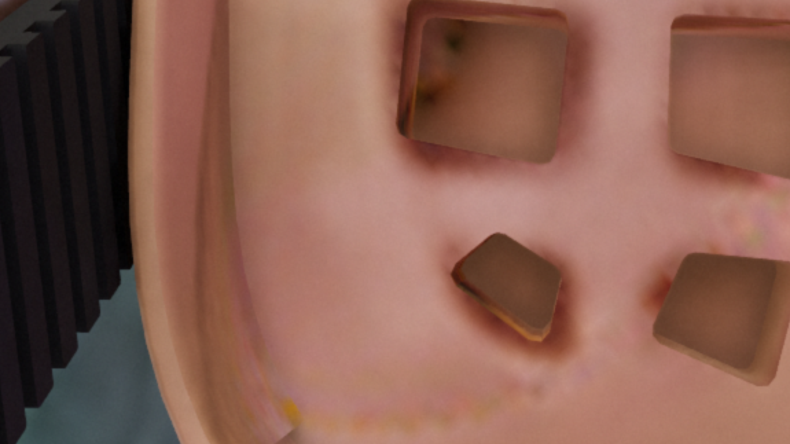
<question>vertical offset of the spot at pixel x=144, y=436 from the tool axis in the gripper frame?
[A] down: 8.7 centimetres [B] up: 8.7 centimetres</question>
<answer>[A] down: 8.7 centimetres</answer>
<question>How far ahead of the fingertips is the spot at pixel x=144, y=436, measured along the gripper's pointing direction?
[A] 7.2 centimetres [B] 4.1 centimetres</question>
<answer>[A] 7.2 centimetres</answer>
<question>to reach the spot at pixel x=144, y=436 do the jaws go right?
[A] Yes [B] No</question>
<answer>[B] No</answer>
